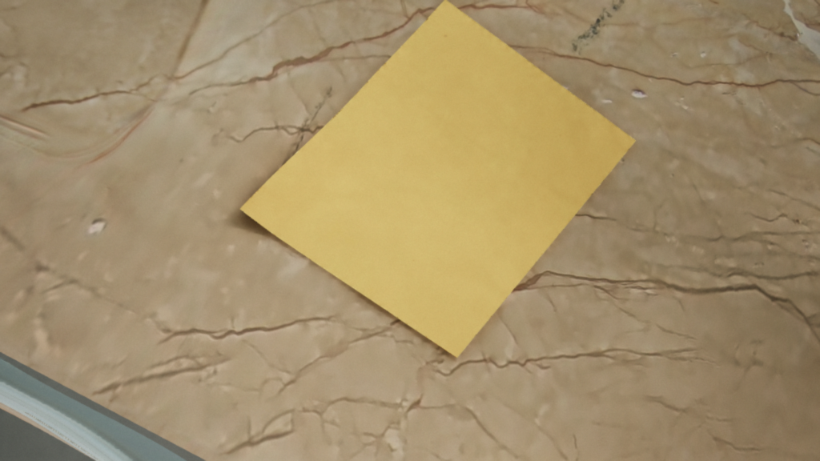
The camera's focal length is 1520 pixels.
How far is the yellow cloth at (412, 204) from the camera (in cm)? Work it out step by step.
Physical size ≈ 17.0 cm
Edges: (347, 284), (530, 62)
Apparent size = √((530 − 347)² + (284 − 62)²) = 288 px
Depth = focal length × physical size / apparent size = 1520 × 17.0 / 288 = 89.7 cm
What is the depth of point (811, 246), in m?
0.875
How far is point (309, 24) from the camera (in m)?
0.912
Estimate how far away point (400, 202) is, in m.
0.886
